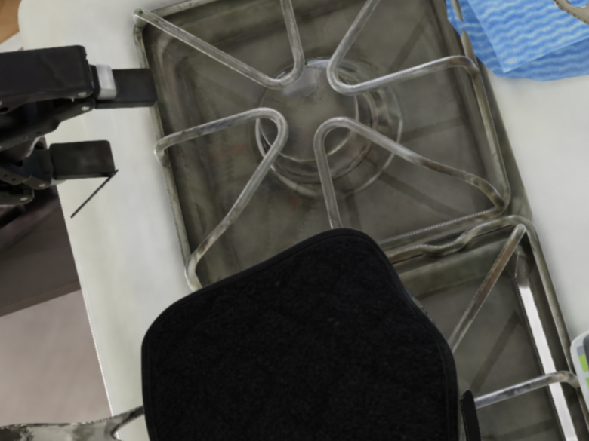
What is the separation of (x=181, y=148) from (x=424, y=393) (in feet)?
1.106

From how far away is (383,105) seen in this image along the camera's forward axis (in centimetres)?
172.0

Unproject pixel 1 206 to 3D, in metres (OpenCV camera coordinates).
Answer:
(-0.299, -0.014, 2.624)

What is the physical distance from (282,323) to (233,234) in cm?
22.7

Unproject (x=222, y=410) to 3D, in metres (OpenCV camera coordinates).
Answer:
(-0.041, 0.109, 1.474)

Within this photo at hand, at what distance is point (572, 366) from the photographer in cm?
161.3

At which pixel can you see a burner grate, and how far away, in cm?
(332, 67), 167.6 cm

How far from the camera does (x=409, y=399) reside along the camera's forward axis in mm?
1457

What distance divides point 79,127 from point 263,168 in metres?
0.144

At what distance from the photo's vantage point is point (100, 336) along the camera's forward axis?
1681 millimetres

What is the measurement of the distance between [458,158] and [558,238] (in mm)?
94

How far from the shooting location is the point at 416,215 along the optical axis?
1.693m

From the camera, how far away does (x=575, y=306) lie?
5.359 feet

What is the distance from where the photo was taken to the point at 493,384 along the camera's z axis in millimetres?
1648

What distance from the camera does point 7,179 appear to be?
4.897ft

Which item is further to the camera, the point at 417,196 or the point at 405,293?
the point at 417,196

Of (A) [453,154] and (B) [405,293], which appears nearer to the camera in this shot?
(B) [405,293]

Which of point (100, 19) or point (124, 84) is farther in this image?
point (100, 19)
